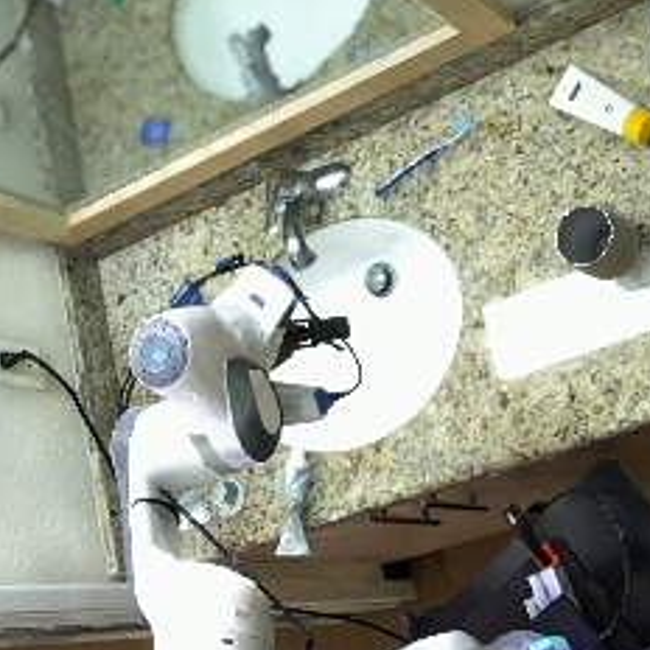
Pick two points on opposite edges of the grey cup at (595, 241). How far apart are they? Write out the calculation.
Real size: about 11.0 cm
Endpoints: (560, 224), (635, 261)
Apparent size = sqrt((635 - 560)^2 + (261 - 224)^2) = 84 px
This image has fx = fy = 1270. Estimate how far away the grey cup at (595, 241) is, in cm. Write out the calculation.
Distance from the camera = focal length * real size / apparent size = 1270 * 11.0 / 84 = 166.3 cm
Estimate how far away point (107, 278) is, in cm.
213.0
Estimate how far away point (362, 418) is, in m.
2.010
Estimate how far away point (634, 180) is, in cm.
169.3
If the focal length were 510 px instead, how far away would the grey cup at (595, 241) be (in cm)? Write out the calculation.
Distance from the camera = focal length * real size / apparent size = 510 * 11.0 / 84 = 66.8 cm
